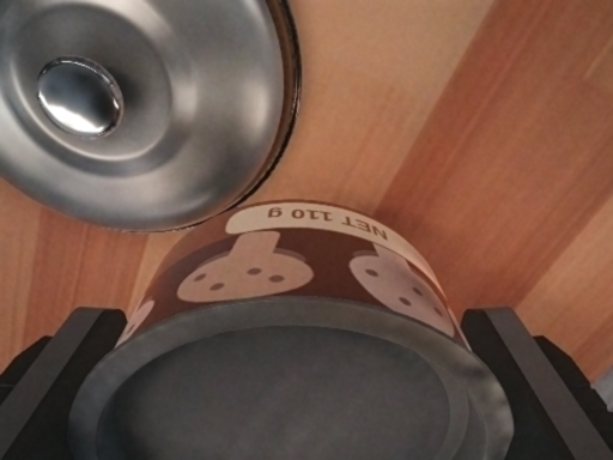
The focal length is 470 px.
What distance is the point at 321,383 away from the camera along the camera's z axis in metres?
0.071

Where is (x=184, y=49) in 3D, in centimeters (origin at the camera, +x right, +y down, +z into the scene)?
(-2.6, -3.8, 10.0)

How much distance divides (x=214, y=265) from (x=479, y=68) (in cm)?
8.5

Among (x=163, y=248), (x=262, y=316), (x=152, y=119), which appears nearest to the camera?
(x=262, y=316)

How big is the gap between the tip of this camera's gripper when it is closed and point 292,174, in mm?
53

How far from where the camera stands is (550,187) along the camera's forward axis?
0.131 metres

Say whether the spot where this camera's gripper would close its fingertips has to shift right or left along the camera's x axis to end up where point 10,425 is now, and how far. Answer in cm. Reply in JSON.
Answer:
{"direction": "left", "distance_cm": 3.6}

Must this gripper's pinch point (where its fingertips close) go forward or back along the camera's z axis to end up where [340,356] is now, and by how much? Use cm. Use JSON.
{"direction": "back", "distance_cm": 2.1}

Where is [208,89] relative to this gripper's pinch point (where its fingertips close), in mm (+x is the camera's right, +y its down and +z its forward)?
(-20, -52, 15)

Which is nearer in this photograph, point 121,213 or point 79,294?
point 121,213

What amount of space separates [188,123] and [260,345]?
0.062 meters

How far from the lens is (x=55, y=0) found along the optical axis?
94mm

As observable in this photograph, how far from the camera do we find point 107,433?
73mm

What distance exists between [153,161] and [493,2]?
87 mm

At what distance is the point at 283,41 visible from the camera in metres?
0.105

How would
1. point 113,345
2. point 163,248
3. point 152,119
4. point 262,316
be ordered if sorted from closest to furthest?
point 262,316 < point 113,345 < point 152,119 < point 163,248

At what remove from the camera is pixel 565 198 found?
13.3 centimetres

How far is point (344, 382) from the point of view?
7.1 cm

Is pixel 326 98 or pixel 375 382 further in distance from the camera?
pixel 326 98

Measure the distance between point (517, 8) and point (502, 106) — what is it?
0.022m

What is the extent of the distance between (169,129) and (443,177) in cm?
7.3

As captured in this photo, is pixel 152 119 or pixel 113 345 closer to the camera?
pixel 113 345

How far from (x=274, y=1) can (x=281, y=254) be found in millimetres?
64

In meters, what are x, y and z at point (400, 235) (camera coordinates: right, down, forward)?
(0.017, 0.001, 0.085)

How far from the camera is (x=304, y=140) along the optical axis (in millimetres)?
123

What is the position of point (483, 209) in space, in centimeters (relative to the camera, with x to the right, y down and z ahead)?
(5.1, -0.6, 13.4)

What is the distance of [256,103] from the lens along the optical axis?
0.108 metres
